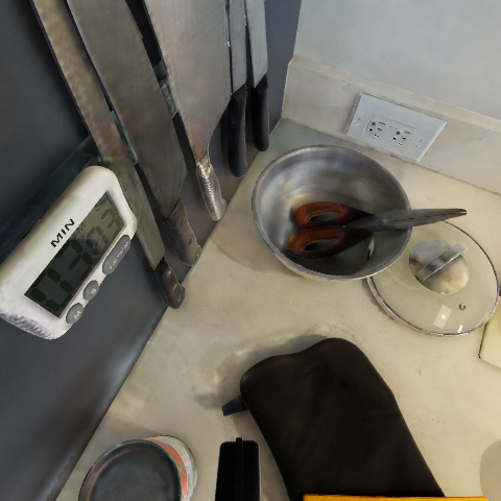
How far should the end effector advance along its axis to be level with the cleaver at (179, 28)?
14.5 centimetres
If you want to line up with the cleaver, is it a left or a right move?
left
How far would my fingertips travel in a straight line to get to the spatula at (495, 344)?
43.4 centimetres
